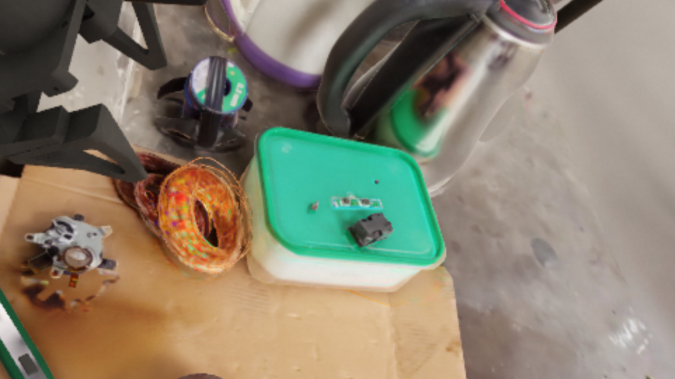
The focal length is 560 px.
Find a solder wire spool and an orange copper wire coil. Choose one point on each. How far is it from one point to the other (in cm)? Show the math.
Solder wire spool: pixel (201, 124), depth ≈ 56.6 cm
Orange copper wire coil: pixel (181, 236), depth ≈ 48.7 cm
Offset in the image plane ≈ 11.8 cm
Depth offset = 56.6 − 48.7 = 7.9 cm
Straight-line distance = √(offset in the image plane² + depth offset²) = √(11.8² + 7.9²) = 14.2 cm
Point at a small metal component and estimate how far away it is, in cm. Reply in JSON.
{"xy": [63, 253], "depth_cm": 45.7}
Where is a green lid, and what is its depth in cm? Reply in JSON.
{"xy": [337, 169], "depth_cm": 56.0}
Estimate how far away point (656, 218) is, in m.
0.899
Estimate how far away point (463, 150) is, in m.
0.637
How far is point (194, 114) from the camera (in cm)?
58.8
